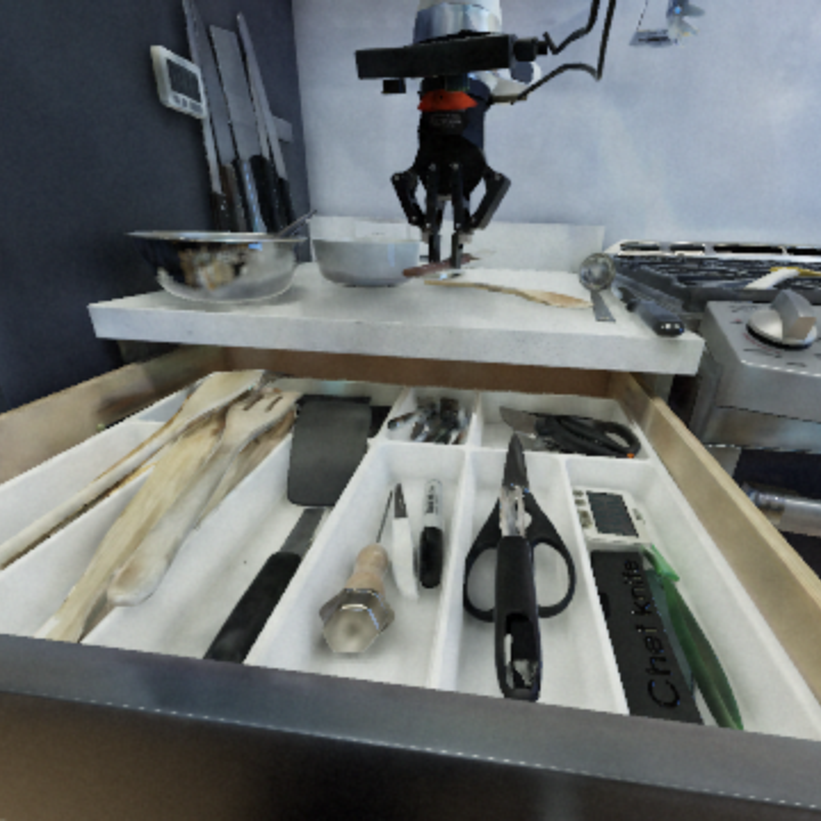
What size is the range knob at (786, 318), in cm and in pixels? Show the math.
Real span ≈ 4.8 cm
Edge pixels: (773, 346), (799, 294)
Span in pixels = √((799 − 773)² + (346 − 294)²) = 58 px
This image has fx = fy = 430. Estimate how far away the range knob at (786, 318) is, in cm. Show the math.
Distance = focal length × real span / span in pixels = 430 × 4.8 / 58 = 35.6 cm
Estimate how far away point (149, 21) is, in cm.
54.1
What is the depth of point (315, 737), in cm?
13.2
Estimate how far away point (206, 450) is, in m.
0.40
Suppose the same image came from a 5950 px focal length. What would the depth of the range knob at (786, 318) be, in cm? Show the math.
Distance = focal length × real span / span in pixels = 5950 × 4.8 / 58 = 492.4 cm
